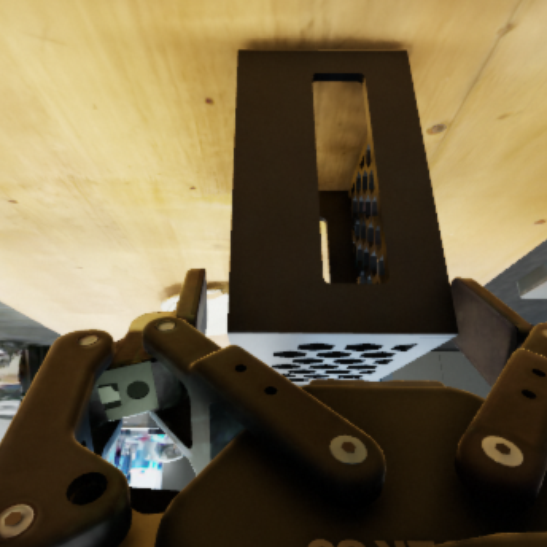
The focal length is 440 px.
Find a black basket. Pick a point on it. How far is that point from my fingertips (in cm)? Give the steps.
Where the fingertips would meet: pixel (324, 277), depth ≈ 17.2 cm
Black basket: pixel (272, 237), depth ≈ 16.4 cm
Forward = object depth − fingertip depth = 16.4 − 17.2 = -0.8 cm
Right of the fingertips ≈ -2.0 cm
Down from the fingertips ≈ -1.5 cm
Total distance = √(forward² + right² + down²) = √((-0.8)² + (-2.0)² + (-1.5)²) = 2.6 cm
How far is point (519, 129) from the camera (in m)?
0.26
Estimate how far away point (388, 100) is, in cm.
19.1
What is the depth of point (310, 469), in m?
0.07
